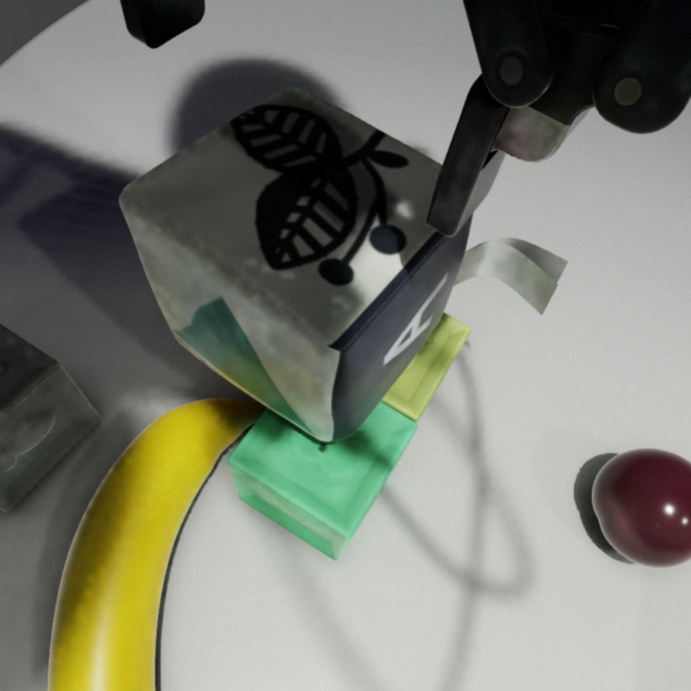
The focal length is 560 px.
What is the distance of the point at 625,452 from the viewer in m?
0.248

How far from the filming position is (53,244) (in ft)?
1.032

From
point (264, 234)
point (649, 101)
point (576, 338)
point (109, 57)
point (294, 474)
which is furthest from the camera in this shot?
point (109, 57)

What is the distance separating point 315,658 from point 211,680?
0.042 m

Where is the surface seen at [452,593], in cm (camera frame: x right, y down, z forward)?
(4.9, 11.2, 23.8)

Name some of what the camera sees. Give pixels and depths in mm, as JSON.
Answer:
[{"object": "dark red plum", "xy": [641, 513], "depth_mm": 222}, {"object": "yellow banana", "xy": [118, 574], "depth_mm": 201}]

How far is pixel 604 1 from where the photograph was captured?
0.303 feet

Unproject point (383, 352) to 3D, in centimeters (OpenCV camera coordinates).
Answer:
(1.3, 0.3, 17.8)

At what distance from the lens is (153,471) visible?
22.2cm

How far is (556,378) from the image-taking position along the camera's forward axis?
302 millimetres

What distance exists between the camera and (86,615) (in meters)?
0.193

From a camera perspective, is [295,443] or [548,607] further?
[548,607]

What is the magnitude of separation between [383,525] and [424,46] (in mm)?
362

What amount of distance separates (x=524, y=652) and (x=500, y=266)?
166 millimetres

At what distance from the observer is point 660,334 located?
325mm

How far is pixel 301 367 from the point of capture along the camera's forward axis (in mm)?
161

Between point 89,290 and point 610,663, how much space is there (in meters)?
0.309

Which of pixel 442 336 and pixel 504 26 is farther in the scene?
pixel 442 336
